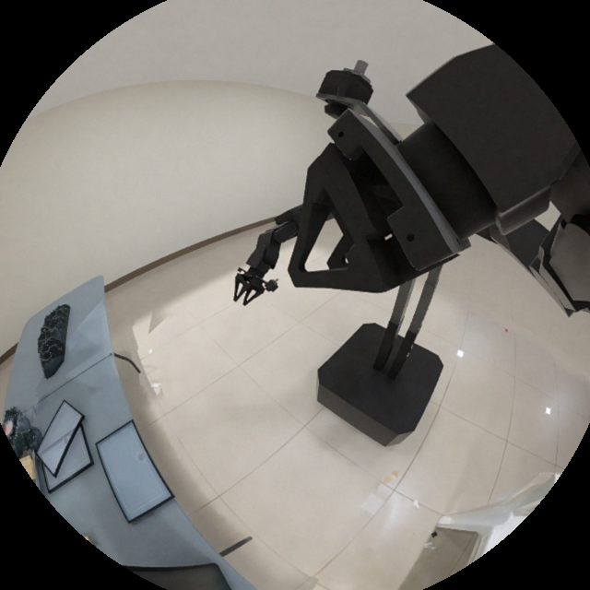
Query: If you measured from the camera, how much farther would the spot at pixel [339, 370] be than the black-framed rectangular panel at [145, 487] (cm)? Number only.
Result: 86.0
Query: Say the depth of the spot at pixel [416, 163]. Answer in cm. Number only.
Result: 6.7
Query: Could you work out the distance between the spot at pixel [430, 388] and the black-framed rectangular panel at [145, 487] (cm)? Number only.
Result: 126.6
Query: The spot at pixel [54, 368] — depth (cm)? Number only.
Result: 45.7
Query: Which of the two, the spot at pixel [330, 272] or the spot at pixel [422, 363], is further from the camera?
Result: spot at pixel [422, 363]
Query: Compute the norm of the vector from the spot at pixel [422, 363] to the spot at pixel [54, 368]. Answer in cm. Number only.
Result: 180.5
